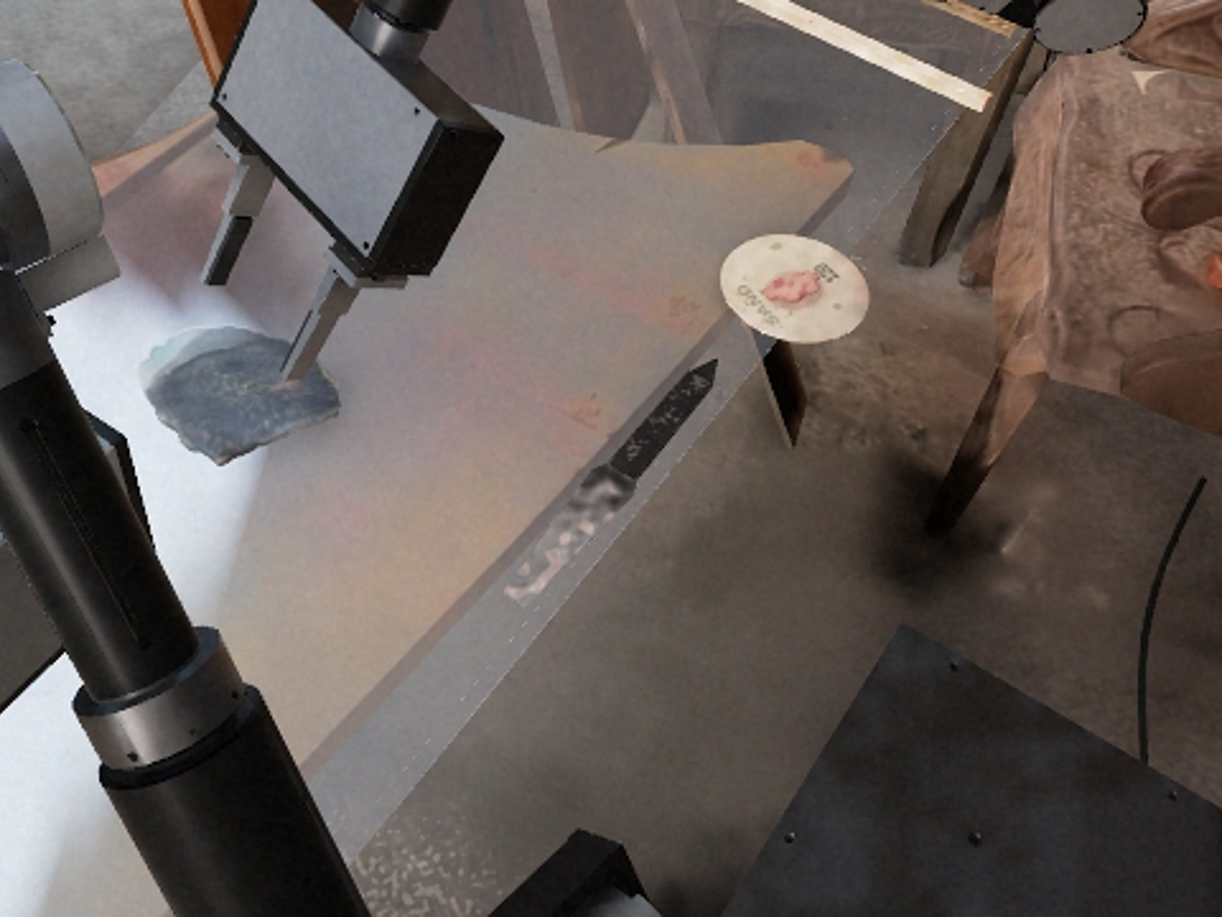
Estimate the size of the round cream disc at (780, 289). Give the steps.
Real size ≈ 9.3 cm
Opposite edges: (720, 289), (867, 289)
Apparent size = 867 − 720 = 147 px
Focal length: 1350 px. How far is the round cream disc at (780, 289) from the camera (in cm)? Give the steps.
Distance from the camera = focal length × real size / apparent size = 1350 × 9.3 / 147 = 85.4 cm
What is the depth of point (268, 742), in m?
0.403
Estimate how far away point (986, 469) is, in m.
1.643
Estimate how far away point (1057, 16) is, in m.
0.739
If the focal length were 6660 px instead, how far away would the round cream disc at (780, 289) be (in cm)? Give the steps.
Distance from the camera = focal length × real size / apparent size = 6660 × 9.3 / 147 = 421.3 cm
